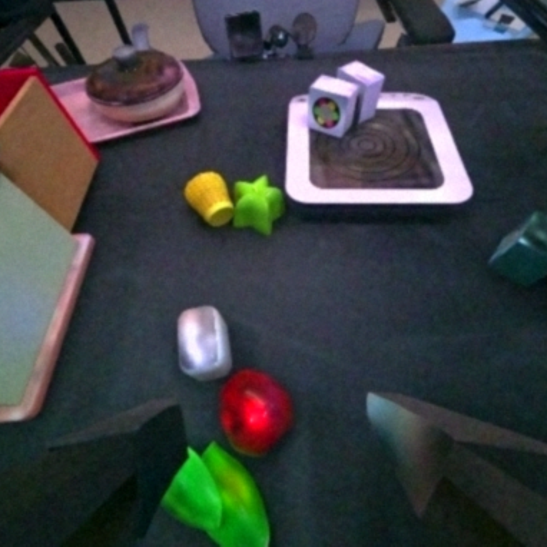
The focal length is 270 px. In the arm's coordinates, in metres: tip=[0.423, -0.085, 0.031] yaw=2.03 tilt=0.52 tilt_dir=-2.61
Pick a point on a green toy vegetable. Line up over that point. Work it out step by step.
Green toy vegetable: pixel (248, 504)
Going straight down, the gripper lands at: (285, 417)
Error right in the image ≈ -0.022 m
Error up in the image ≈ -0.043 m
Image right, in the arm's axes = (cos(yaw), sin(yaw)) = (cos(2.03), sin(2.03)) = (-0.443, 0.896)
Image up, in the arm's axes = (-sin(yaw), cos(yaw)) = (-0.896, -0.443)
Move = error right × image right + error up × image up = -0.022 × (-0.443, 0.896) + (-0.043) × (-0.896, -0.443) = (0.048, -0.001) m
Target = tip + move = (0.423, -0.085) + (0.048, -0.001) = (0.471, -0.086) m
Length of the move = √(0.048² + (-0.001)²) = 0.048 m
Lined up already (within 0.02 m)? 0.048 ≥ 0.02, so no
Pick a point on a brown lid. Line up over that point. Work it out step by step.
Brown lid: pixel (113, 75)
Going straight down, the gripper lands at: (285, 417)
Error right in the image ≈ -0.190 m
Error up in the image ≈ 0.348 m
Image right, in the arm's axes = (cos(yaw), sin(yaw)) = (cos(2.03), sin(2.03)) = (-0.443, 0.896)
Image up, in the arm's axes = (-sin(yaw), cos(yaw)) = (-0.896, -0.443)
Move = error right × image right + error up × image up = -0.190 × (-0.443, 0.896) + 0.348 × (-0.896, -0.443) = (-0.228, -0.324) m
Target = tip + move = (0.423, -0.085) + (-0.228, -0.324) = (0.195, -0.409) m
Length of the move = √((-0.228)² + (-0.324)²) = 0.396 m
Lined up already (within 0.02 m)? 0.396 ≥ 0.02, so no
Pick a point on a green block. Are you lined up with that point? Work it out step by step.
Green block: pixel (526, 242)
Going straight down, the gripper lands at: (285, 417)
Error right in the image ≈ 0.171 m
Error up in the image ≈ 0.106 m
Image right, in the arm's axes = (cos(yaw), sin(yaw)) = (cos(2.03), sin(2.03)) = (-0.443, 0.896)
Image up, in the arm's axes = (-sin(yaw), cos(yaw)) = (-0.896, -0.443)
Move = error right × image right + error up × image up = 0.171 × (-0.443, 0.896) + 0.106 × (-0.896, -0.443) = (-0.171, 0.106) m
Target = tip + move = (0.423, -0.085) + (-0.171, 0.106) = (0.252, 0.021) m
Length of the move = √((-0.171)² + 0.106²) = 0.201 m
Lined up (within 0.02 m)? 0.201 ≥ 0.02, so no
